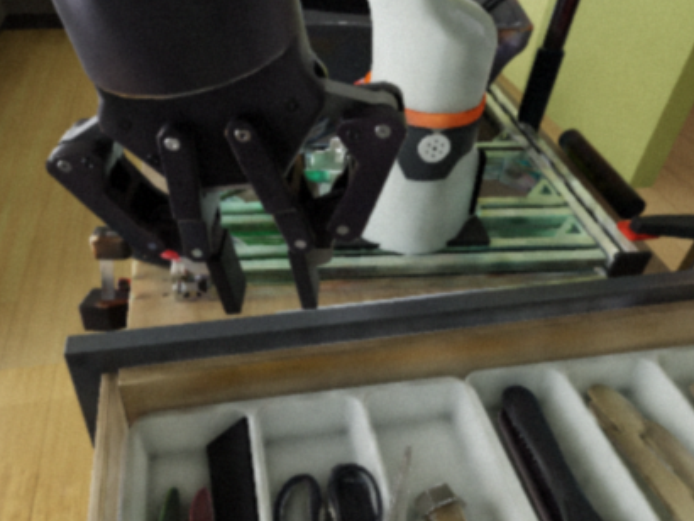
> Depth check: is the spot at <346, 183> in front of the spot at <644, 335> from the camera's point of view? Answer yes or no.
Yes
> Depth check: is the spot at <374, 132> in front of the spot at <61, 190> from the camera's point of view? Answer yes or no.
Yes
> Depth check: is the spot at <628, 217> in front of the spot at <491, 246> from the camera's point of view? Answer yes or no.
No
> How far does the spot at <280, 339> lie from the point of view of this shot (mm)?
Somewhere near 470 millimeters.
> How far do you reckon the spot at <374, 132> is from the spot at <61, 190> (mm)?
Close to 2060 millimeters.
